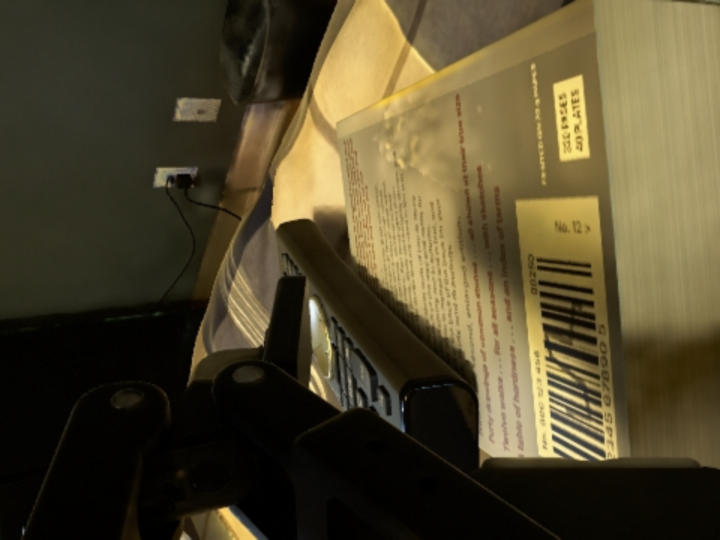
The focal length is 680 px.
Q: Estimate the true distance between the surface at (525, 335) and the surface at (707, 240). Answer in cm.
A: 4.5
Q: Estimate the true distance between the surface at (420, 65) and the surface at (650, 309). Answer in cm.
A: 17.6
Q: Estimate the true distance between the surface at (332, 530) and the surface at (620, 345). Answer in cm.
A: 6.6
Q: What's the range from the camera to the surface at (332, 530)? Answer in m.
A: 0.092
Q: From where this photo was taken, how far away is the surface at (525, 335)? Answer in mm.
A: 160
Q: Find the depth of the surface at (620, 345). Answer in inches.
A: 5.0
